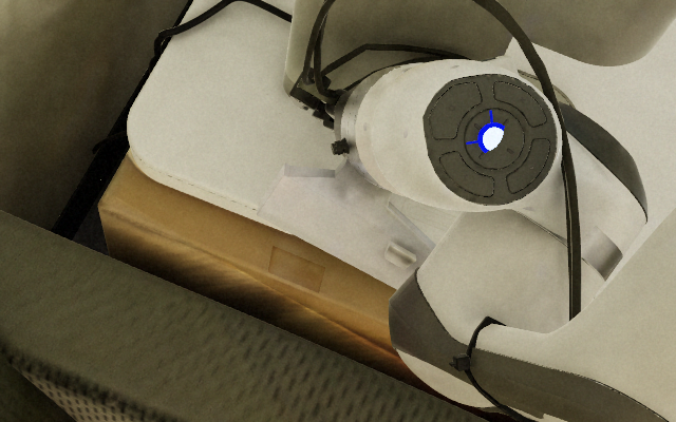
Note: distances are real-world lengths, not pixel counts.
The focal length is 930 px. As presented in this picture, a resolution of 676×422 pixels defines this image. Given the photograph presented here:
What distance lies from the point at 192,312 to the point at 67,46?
1.688ft

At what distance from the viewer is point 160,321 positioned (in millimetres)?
799

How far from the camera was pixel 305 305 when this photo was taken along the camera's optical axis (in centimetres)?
84.7

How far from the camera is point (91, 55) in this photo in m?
1.261

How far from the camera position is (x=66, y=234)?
144.5cm

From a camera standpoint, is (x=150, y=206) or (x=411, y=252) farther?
(x=150, y=206)

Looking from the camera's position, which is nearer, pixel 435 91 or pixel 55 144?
pixel 435 91

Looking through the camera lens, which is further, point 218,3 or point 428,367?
point 218,3

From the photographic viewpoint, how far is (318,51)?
64.2 cm

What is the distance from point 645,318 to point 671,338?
0.049 ft

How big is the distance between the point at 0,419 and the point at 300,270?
10.94 inches

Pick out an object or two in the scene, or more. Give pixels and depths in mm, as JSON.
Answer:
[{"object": "black power cord", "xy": [208, 12], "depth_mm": 870}]

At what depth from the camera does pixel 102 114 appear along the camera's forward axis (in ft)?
4.606

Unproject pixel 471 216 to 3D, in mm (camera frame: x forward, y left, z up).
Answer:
(554, -80, -3)

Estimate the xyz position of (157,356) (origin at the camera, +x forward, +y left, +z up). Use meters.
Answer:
(0.785, 0.153, -0.123)

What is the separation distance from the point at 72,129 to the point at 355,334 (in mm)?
629

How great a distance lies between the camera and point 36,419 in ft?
2.664

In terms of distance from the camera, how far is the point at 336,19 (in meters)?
0.729
